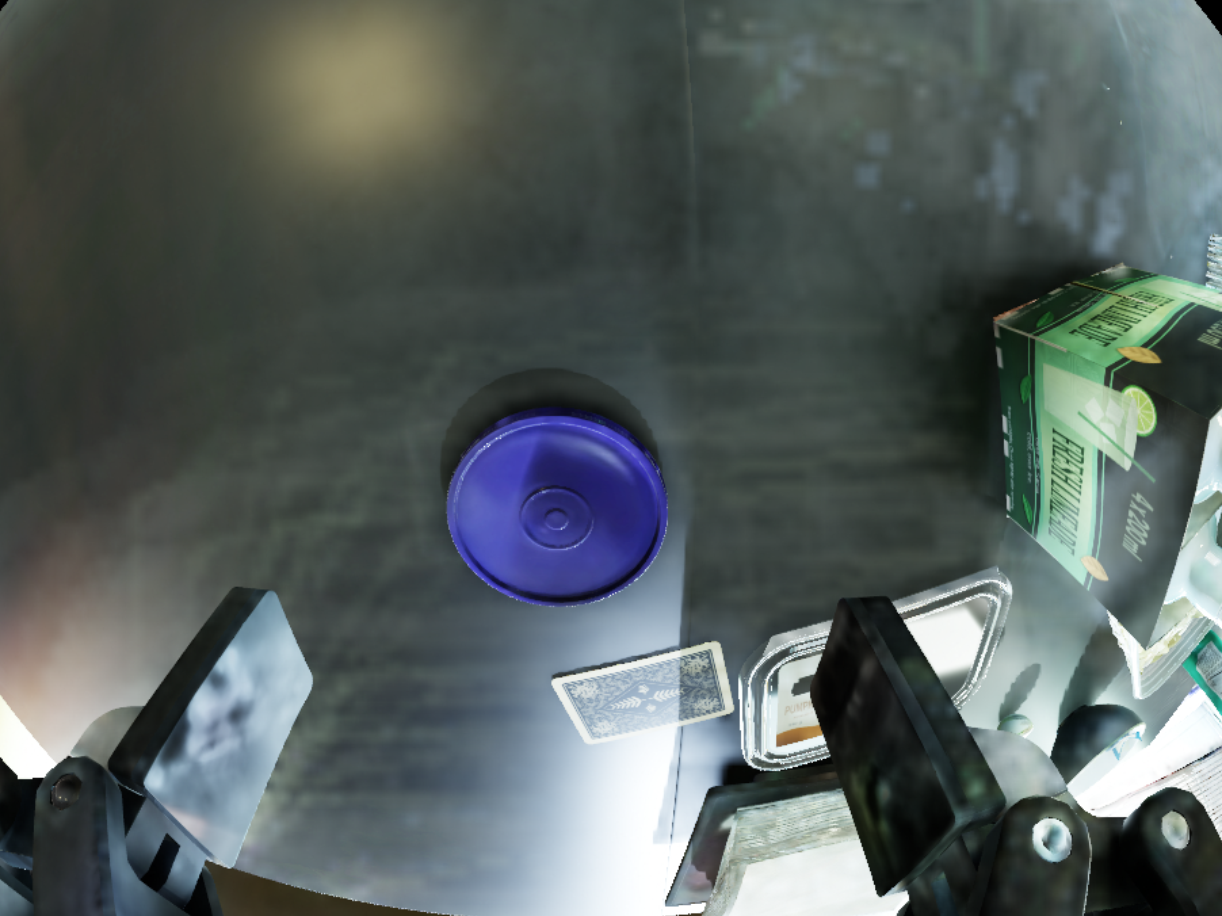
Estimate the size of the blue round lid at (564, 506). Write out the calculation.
Real size ≈ 8.7 cm
Opposite edges: (447, 506), (667, 506)
Size in the image = 667 - 447 = 220 px
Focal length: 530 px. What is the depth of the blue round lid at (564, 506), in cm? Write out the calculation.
Depth = focal length × real size / size in the image = 530 × 8.7 / 220 = 21.0 cm
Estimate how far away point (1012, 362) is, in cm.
17.3
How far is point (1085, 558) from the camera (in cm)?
15.7
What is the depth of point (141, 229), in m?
0.147
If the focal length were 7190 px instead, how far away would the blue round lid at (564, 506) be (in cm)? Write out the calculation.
Depth = focal length × real size / size in the image = 7190 × 8.7 / 220 = 284.3 cm
